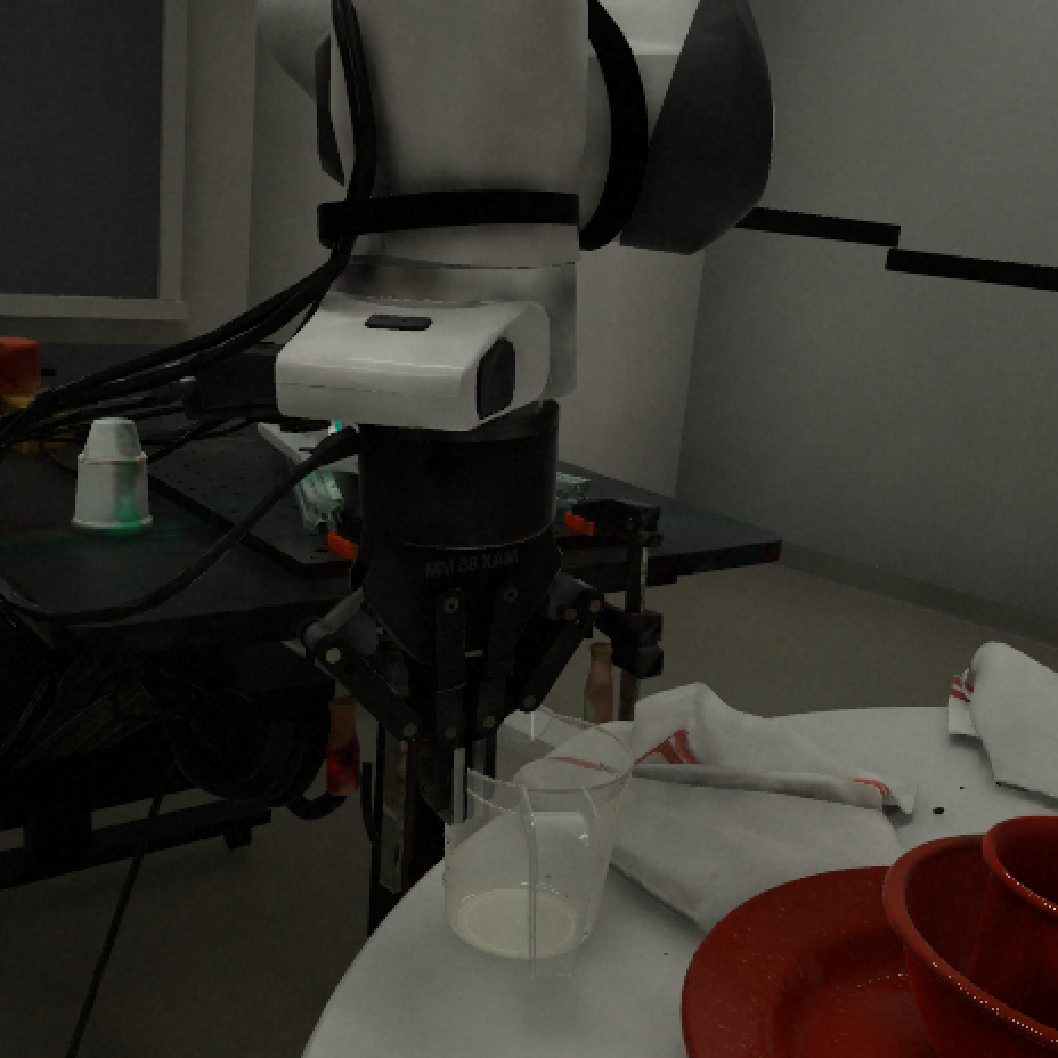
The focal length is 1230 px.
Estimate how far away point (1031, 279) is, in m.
1.301
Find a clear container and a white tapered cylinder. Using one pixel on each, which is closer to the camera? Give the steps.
Clear container: at (550, 799), depth ≈ 49.2 cm
White tapered cylinder: at (110, 473), depth ≈ 84.3 cm
Depths: 49.2 < 84.3
Closer to the camera: clear container
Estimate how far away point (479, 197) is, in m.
0.396
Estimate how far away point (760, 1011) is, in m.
0.466
